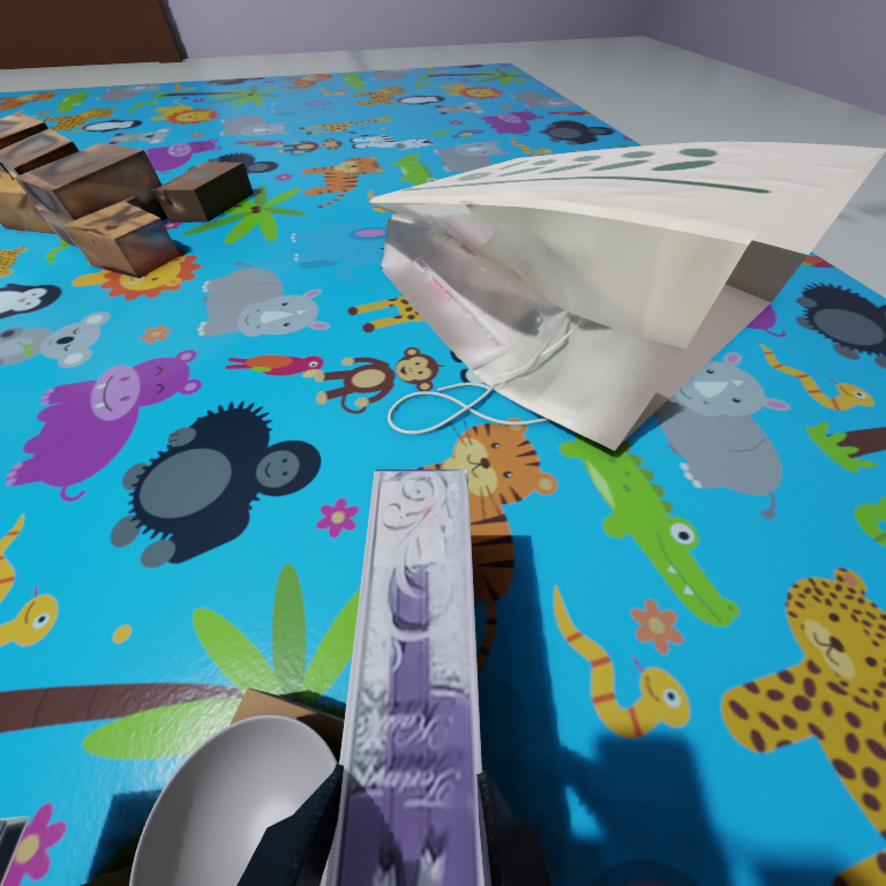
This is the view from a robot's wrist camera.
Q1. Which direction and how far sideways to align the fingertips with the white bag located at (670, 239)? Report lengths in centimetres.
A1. 16.1 cm right, roughly.

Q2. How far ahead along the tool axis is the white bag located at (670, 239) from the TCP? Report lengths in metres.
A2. 0.091 m forward.

